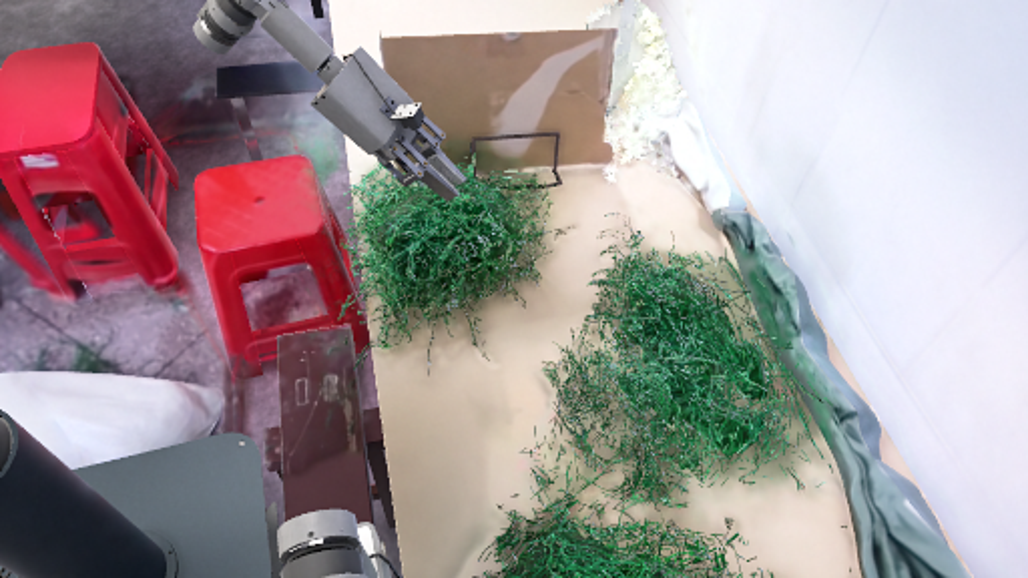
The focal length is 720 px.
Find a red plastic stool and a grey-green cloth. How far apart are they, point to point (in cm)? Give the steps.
Red plastic stool: at (83, 103), depth ≈ 183.0 cm
Grey-green cloth: at (894, 552), depth ≈ 86.4 cm
Gap in the image plane ≈ 174.1 cm
Depth gap = 183.0 - 86.4 = 96.6 cm
Distance = √(gap in the image plane² + depth gap²) = √(174.1² + 96.6²) = 199.1 cm
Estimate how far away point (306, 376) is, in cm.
135.6
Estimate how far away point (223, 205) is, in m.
1.713
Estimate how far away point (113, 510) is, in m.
1.207
